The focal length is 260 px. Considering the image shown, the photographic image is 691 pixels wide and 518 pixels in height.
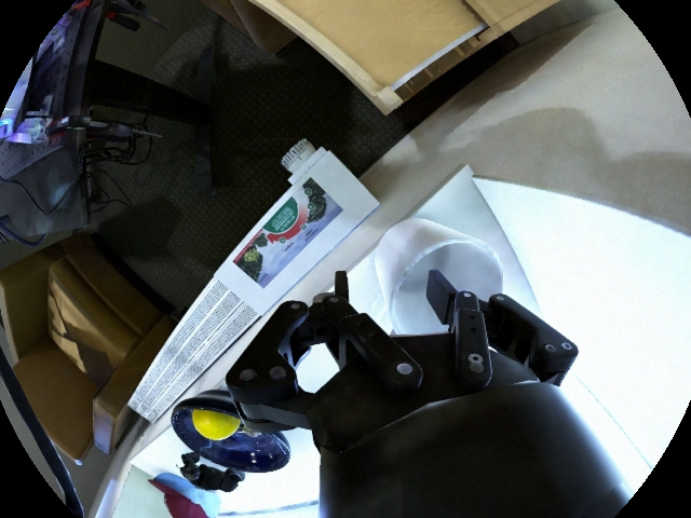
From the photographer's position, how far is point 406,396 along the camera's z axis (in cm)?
6.8

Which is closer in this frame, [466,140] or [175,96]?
[466,140]

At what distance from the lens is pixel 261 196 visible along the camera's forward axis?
95.8cm

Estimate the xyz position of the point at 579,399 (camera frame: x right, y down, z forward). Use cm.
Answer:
(37.0, 22.3, 24.1)

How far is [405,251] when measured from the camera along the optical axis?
0.571 feet

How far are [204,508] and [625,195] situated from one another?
41.75 inches

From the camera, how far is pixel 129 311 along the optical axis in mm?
834

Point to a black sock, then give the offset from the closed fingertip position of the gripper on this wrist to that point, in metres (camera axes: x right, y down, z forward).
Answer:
(213, 481), offset (-0.319, 0.475, 0.186)

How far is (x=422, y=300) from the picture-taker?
24.6cm

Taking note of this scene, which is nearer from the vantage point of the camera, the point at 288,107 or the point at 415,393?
the point at 415,393

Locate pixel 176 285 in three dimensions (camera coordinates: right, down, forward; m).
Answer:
(-0.821, 0.129, 1.060)

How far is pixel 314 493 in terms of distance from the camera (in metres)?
0.50

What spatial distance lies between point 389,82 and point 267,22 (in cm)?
59.2

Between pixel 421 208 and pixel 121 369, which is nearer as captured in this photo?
pixel 421 208

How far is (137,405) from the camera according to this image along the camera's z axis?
1.871 feet

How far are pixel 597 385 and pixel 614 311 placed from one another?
0.24 m

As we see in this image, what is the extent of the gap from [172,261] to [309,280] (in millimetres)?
969

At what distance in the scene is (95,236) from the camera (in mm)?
901
